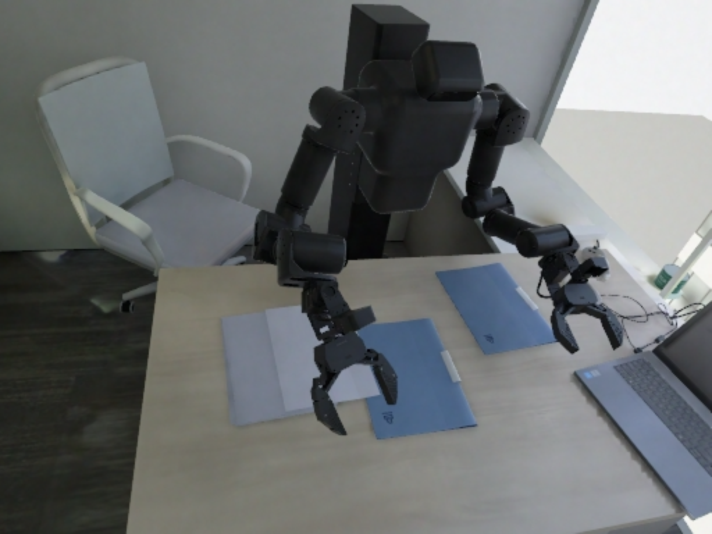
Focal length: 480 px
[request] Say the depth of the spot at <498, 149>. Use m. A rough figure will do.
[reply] The depth of the spot at <498, 149> is 1.3 m.
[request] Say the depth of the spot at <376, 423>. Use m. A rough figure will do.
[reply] The depth of the spot at <376, 423> is 1.0 m.
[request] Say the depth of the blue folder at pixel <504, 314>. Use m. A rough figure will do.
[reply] The depth of the blue folder at pixel <504, 314> is 1.3 m.
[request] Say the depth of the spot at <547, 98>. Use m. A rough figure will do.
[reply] The depth of the spot at <547, 98> is 2.3 m.
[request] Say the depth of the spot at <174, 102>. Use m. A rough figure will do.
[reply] The depth of the spot at <174, 102> is 2.0 m.
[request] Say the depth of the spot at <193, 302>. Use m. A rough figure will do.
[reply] The depth of the spot at <193, 302> is 1.2 m.
